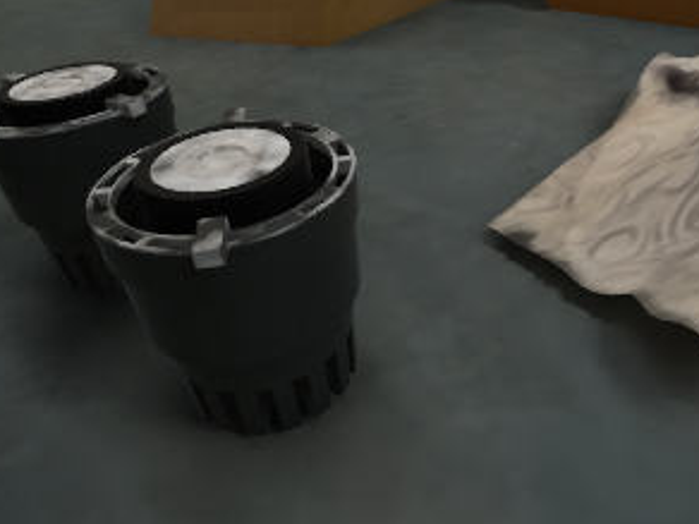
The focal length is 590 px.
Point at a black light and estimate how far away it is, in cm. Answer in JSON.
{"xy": [276, 288], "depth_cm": 12.9}
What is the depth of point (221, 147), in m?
0.15
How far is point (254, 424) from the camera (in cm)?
15.6
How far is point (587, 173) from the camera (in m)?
0.24
